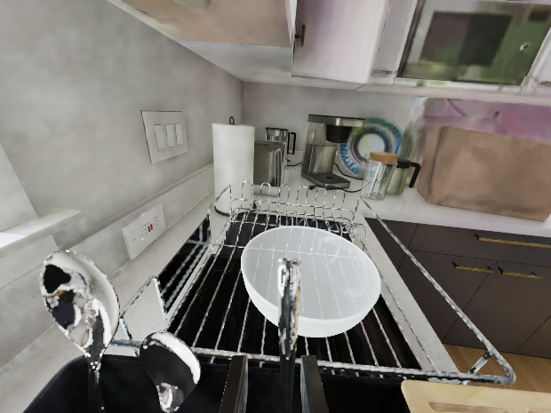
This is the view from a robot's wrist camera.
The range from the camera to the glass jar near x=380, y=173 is 0.84m.
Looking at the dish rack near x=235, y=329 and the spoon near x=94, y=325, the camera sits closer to the spoon.
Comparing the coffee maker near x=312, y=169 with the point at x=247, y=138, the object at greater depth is the coffee maker near x=312, y=169.
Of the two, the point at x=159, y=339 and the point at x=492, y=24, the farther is the point at x=492, y=24.
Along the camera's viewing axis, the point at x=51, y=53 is 0.29m out.
